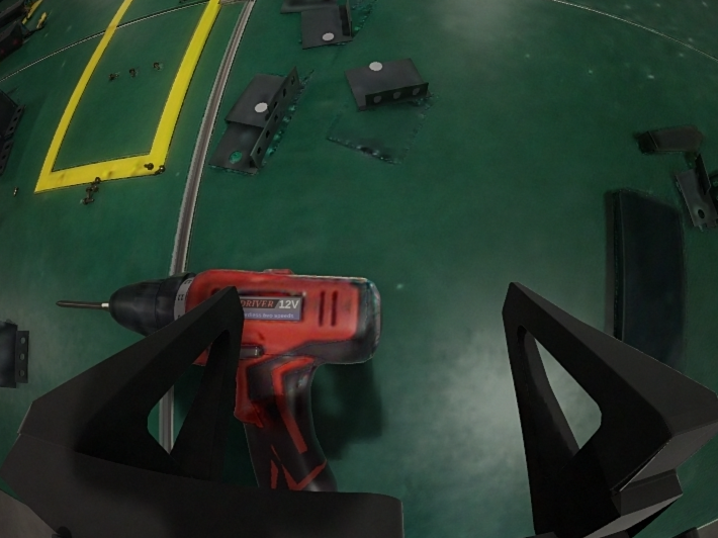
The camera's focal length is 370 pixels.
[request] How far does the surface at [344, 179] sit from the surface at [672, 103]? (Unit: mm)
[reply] 392
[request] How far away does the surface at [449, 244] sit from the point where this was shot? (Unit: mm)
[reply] 260
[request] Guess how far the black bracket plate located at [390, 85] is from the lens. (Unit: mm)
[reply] 299
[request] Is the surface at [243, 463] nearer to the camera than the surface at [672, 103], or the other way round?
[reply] surface at [243, 463]
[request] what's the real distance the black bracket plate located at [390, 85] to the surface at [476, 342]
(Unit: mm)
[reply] 224
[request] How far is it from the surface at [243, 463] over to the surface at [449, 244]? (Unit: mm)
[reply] 213
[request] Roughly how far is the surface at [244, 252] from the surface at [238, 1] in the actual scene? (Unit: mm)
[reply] 335
